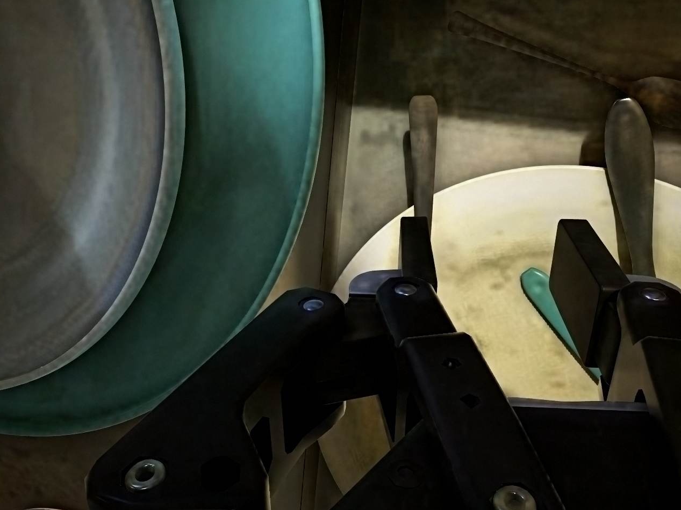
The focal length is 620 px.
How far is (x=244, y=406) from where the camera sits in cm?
9.4

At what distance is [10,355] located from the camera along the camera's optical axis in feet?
0.71

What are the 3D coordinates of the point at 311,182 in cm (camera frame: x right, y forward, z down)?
(-0.8, 17.6, -2.1)

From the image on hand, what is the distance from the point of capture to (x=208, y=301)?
0.21m

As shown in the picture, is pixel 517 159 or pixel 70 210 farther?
pixel 517 159

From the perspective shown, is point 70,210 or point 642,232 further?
point 642,232

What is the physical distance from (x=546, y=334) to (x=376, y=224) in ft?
0.37

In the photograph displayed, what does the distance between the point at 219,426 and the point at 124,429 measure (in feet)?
0.57

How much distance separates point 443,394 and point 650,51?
0.28m

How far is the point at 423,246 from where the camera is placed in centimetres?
14.7

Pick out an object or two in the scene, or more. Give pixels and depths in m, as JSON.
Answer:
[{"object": "teaspoon", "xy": [654, 99], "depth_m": 0.306}, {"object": "dark metal utensil", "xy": [633, 204], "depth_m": 0.296}]

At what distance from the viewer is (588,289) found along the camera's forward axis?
13.7 centimetres

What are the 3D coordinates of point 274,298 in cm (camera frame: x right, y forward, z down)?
(-3.2, 29.6, 2.1)

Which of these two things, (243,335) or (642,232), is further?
(642,232)

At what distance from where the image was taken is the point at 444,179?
34.6 centimetres

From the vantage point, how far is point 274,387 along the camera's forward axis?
0.10 m

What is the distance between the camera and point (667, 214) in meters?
0.30

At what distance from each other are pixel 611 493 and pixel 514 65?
0.28 meters
